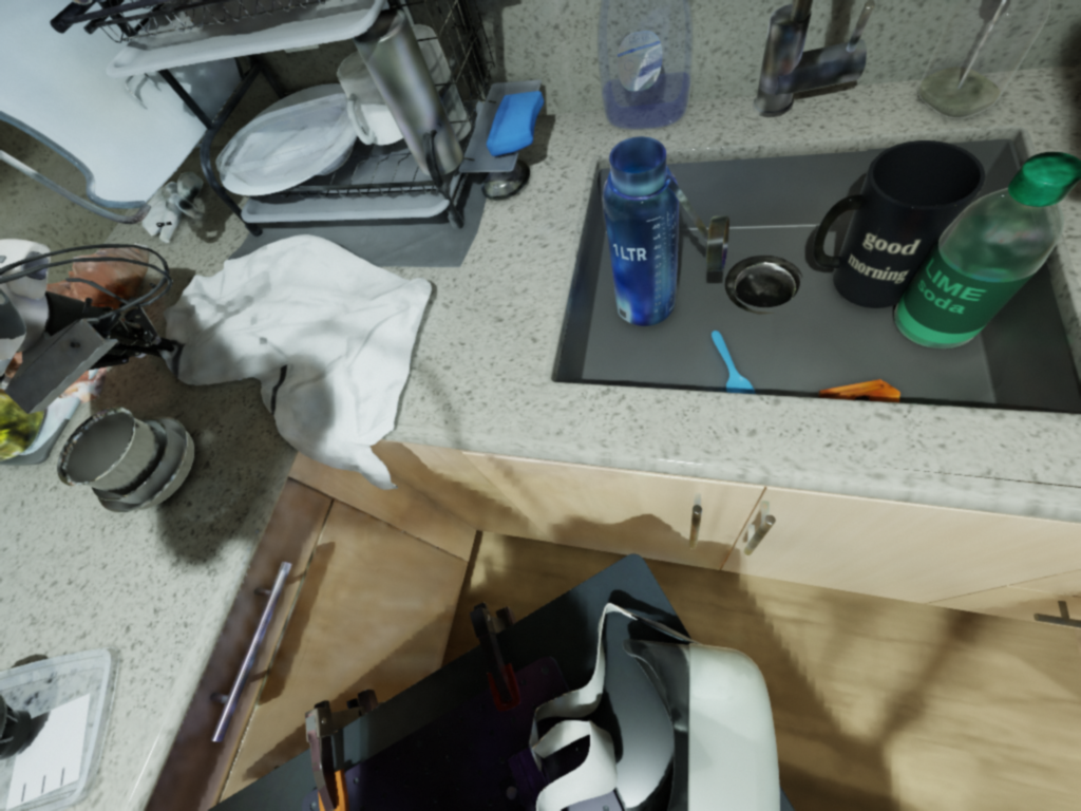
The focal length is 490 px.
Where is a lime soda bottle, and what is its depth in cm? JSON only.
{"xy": [1013, 230], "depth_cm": 49.3}
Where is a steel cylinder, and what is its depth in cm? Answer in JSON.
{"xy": [397, 45], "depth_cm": 55.2}
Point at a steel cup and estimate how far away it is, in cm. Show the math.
Position in the image: (98, 450)
Opposite edges: (73, 432), (147, 479)
Span in pixels = sqrt((147 - 73)^2 + (479 - 432)^2) = 88 px
Physical span ≈ 11.1 cm
Distance = focal length * physical span / span in pixels = 490 * 11.1 / 88 = 61.8 cm
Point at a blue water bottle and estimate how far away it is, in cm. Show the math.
Position in the image: (651, 189)
Opposite edges: (607, 236), (729, 219)
Span in pixels = sqrt((729 - 607)^2 + (236 - 219)^2) = 123 px
Physical span ≈ 15.0 cm
Distance = focal length * physical span / span in pixels = 490 * 15.0 / 123 = 59.8 cm
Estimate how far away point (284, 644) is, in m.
0.705
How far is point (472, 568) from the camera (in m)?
1.399
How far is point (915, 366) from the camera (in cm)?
65.8
